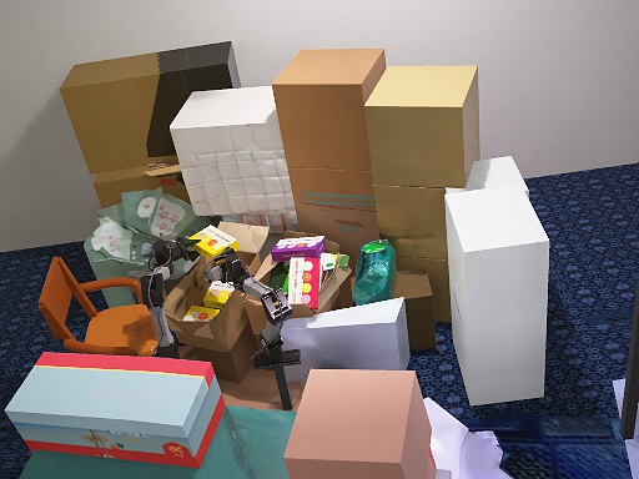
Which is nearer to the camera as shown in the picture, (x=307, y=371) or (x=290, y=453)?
(x=290, y=453)

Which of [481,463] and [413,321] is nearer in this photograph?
[481,463]

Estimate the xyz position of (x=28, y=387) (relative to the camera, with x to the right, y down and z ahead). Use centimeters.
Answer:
(-116.8, 59.3, 302.4)

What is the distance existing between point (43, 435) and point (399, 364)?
1.547m

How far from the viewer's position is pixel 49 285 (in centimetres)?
337.1

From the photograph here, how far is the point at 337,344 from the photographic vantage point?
3.425 m

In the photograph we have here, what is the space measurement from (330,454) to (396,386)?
0.338 m

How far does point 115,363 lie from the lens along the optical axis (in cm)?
303.6

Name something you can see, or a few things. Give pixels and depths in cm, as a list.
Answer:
- yellow product box (212, 248): 340.6 cm
- open carton (332, 288): 348.4 cm

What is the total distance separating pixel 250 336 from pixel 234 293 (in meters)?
0.347

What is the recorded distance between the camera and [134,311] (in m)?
3.731

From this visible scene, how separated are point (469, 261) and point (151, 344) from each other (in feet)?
5.046

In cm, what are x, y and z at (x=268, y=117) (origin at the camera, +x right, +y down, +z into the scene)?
(-23.5, -56.7, 351.2)

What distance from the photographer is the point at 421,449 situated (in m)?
2.446

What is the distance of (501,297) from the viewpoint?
2.995 meters

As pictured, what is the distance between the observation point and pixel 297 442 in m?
2.346

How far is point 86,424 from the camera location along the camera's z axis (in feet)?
9.423

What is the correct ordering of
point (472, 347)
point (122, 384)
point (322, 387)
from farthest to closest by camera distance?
1. point (472, 347)
2. point (122, 384)
3. point (322, 387)
